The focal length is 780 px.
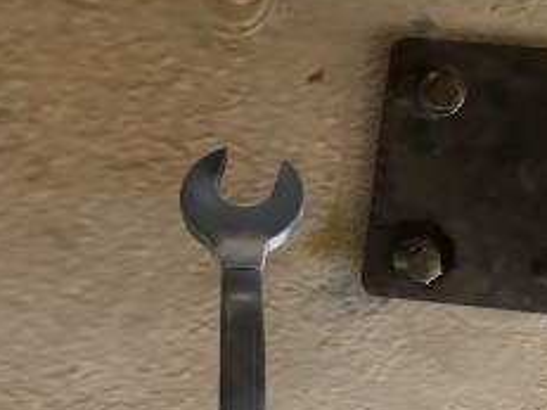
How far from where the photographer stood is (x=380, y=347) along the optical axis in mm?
365

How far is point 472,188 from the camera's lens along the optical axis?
35.0 cm

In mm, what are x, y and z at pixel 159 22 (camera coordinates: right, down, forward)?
(-51, -81, 344)

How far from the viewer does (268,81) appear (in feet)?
1.15

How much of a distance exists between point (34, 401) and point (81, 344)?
37mm

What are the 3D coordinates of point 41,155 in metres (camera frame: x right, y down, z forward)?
(-0.106, -0.023, 0.350)

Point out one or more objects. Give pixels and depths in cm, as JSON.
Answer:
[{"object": "black metal wall plate", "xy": [481, 162], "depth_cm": 34.8}]

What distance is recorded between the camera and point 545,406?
37.1cm

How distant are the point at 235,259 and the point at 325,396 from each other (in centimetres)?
17.5

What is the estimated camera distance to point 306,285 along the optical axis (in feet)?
1.18

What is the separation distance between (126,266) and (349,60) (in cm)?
13.7

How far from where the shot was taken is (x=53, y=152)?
1.150 feet

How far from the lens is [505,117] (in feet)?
1.14

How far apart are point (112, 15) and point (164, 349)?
6.05 inches

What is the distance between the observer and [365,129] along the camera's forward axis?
0.35 m
